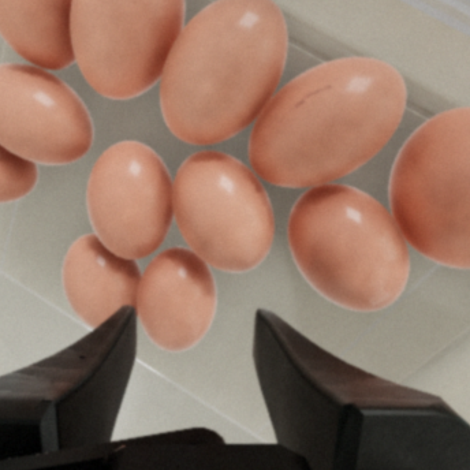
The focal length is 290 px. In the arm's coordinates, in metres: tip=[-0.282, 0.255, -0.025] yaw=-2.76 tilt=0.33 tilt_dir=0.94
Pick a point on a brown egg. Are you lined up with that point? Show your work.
Brown egg: pixel (179, 272)
Going straight down, the gripper lands at: (208, 294)
Offset right in the picture: about -0.014 m
Offset up in the picture: about 0.012 m
Picture right, in the arm's axes = (cos(yaw), sin(yaw)) = (cos(-2.76), sin(-2.76)) = (-0.928, -0.372)
Picture up, in the arm's axes = (-sin(yaw), cos(yaw)) = (0.372, -0.928)
Move = offset right * picture right + offset up * picture up = -0.014 * (-0.928, -0.372) + 0.012 * (0.372, -0.928) = (0.017, -0.006) m
New position = tip + move = (-0.282, 0.255) + (0.017, -0.006) = (-0.265, 0.249) m
Distance to move = sqrt(0.017^2 + (-0.006)^2) = 0.018 m
Lined up (within 0.02 m)? 0.018 < 0.02, so yes
